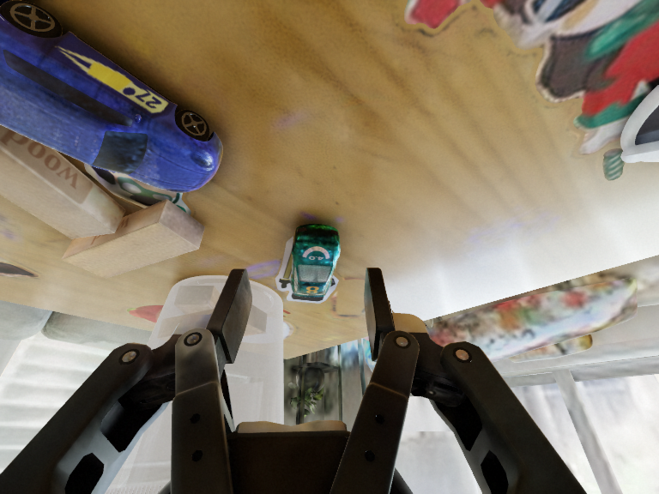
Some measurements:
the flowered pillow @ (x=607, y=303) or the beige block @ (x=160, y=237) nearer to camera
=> the beige block
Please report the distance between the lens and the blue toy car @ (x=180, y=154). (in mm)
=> 97 mm
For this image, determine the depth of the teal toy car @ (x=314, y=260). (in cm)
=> 16.2 cm
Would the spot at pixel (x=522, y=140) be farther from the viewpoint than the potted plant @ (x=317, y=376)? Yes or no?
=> no
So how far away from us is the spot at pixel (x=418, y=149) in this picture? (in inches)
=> 4.7 in
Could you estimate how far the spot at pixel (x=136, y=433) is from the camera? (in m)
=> 0.097 m
